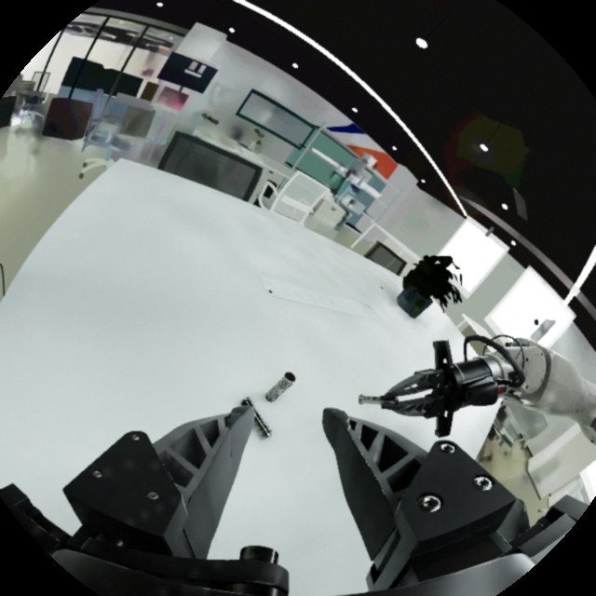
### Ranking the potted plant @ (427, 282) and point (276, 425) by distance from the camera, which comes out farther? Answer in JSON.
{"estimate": "potted plant @ (427, 282)"}

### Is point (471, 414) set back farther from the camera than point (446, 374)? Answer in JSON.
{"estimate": true}

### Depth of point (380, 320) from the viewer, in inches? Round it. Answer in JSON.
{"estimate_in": 32}

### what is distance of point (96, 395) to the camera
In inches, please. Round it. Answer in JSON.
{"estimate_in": 7}

